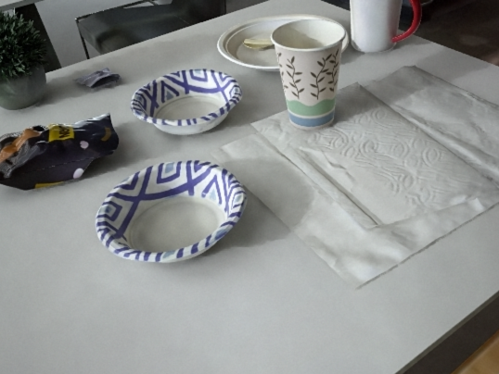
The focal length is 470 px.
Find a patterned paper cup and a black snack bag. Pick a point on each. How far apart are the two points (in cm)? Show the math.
Patterned paper cup: at (306, 43), depth ≈ 59.5 cm
Black snack bag: at (96, 142), depth ≈ 56.0 cm
Gap across the image ≈ 28.4 cm
Depth gap = 59.5 − 56.0 = 3.5 cm
Straight-line distance = √(gap across the image² + depth gap²) = √(28.4² + 3.5²) = 28.6 cm
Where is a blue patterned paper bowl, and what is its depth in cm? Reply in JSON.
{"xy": [185, 100], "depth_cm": 69.2}
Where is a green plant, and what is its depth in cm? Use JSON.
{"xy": [22, 88], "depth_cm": 68.2}
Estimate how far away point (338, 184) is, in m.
0.525
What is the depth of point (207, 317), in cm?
41.1
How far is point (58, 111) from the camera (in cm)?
70.2
